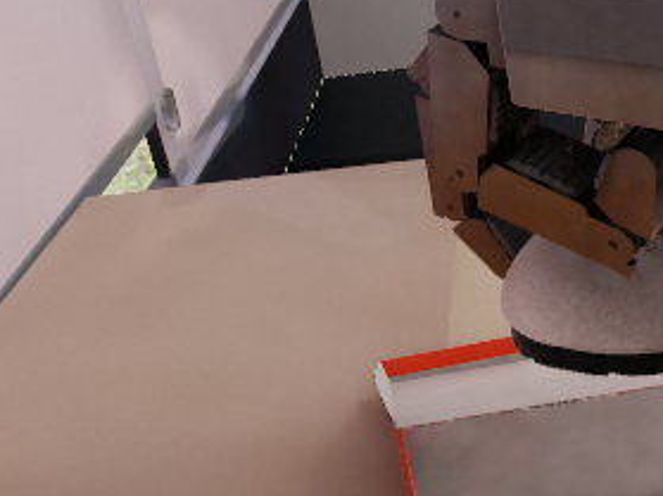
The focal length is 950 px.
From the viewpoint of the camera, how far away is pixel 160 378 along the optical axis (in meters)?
0.70

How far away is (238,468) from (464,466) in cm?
17.0

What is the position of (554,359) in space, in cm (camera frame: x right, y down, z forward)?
(6.9, 3.4, 29.3)

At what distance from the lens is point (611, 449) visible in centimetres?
49.5

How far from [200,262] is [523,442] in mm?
426

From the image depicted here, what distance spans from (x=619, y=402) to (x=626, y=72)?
0.969 ft

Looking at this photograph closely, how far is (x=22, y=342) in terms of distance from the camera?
782 mm

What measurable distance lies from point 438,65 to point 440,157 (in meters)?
0.03

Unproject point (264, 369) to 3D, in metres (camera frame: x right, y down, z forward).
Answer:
(-0.048, 0.088, 0.689)

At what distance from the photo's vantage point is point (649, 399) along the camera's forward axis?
479mm

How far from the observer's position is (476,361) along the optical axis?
63.5 centimetres

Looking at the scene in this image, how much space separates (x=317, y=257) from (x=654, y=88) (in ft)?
1.99

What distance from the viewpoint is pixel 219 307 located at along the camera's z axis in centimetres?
77.3

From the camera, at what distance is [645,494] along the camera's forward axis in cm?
51.3

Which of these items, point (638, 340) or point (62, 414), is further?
point (62, 414)

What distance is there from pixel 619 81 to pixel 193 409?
19.50 inches

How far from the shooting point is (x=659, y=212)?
25.0cm

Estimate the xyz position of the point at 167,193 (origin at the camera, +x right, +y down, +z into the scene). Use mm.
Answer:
(-171, -57, 986)

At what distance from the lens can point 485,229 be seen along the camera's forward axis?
0.34 m
